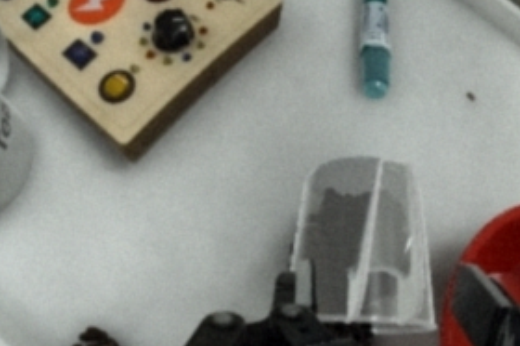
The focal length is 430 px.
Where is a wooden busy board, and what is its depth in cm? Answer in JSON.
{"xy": [114, 62], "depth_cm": 24.1}
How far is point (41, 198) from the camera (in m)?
0.24
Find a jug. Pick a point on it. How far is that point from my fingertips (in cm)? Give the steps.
Where the fingertips would meet: at (382, 278), depth ≈ 16.7 cm
Jug: at (387, 257), depth ≈ 17.1 cm
Forward = object depth - fingertip depth = 17.1 - 16.7 = 0.4 cm
Right of the fingertips ≈ 0.3 cm
Down from the fingertips ≈ -0.8 cm
Straight-line distance = √(forward² + right² + down²) = √(0.4² + 0.3² + (-0.8)²) = 0.9 cm
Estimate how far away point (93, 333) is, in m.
0.22
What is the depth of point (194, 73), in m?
0.25
